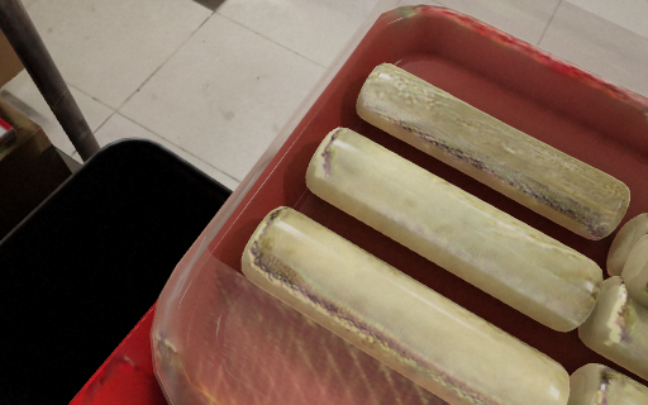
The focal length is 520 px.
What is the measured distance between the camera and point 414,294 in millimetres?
281

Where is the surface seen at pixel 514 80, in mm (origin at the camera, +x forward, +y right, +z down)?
(402, 147, -94)

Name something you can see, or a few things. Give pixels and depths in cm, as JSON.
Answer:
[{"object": "pale yellow cylinder", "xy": [465, 251], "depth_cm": 30.2}]

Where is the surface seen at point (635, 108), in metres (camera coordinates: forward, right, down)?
(0.378, 0.226, -0.068)

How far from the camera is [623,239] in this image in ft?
1.084

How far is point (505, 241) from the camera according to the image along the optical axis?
11.83 inches

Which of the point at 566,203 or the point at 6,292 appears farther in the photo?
the point at 6,292

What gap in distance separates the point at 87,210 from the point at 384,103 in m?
0.522

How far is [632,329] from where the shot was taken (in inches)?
11.19

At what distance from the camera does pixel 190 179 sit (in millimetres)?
694

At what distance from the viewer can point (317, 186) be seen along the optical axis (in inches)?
12.81

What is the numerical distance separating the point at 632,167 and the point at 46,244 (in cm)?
66.3

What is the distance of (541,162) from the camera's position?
335 mm

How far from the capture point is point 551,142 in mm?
389

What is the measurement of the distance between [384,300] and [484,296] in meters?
0.087

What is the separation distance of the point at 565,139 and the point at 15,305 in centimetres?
68.5

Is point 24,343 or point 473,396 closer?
point 473,396
